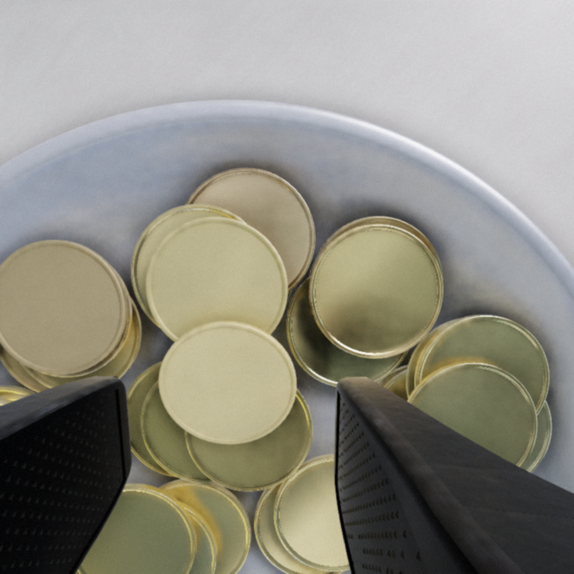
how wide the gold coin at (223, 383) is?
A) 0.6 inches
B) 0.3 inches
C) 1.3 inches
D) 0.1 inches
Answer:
C) 1.3 inches
